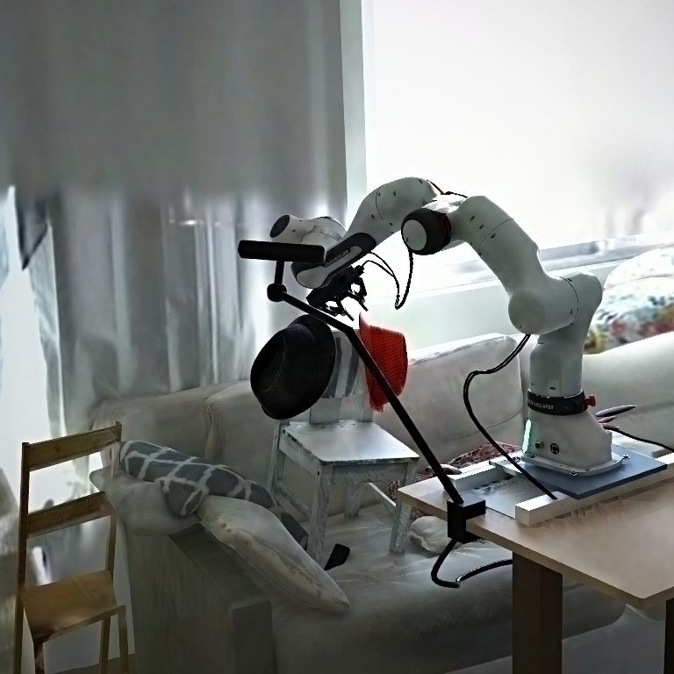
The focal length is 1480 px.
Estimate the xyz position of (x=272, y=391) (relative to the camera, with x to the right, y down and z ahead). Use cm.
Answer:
(-15.8, 13.4, 361.1)

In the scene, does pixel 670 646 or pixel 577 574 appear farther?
pixel 670 646

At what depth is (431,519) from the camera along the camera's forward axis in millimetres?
3699

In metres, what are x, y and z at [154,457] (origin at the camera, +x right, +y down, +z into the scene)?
(-0.444, 0.293, 3.587)

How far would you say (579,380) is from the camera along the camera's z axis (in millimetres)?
3118

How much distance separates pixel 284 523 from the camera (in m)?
3.56

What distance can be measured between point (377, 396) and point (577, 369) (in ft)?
2.47

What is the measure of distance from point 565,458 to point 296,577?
0.65 meters

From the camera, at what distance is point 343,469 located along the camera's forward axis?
353.2 cm

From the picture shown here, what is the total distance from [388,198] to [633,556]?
39.16 inches

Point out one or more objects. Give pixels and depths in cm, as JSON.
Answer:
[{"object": "white chair", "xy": [359, 458], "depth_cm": 354.0}, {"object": "black hat", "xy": [293, 379], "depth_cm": 362.1}, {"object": "beige cushion", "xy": [241, 522], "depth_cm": 323.6}]

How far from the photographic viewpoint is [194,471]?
3.47 metres

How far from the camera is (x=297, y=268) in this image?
3.47 meters

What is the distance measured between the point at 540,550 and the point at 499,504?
239 millimetres

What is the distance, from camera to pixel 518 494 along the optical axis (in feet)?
10.11

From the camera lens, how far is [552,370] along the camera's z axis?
308.6cm

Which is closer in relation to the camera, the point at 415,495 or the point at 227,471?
the point at 415,495
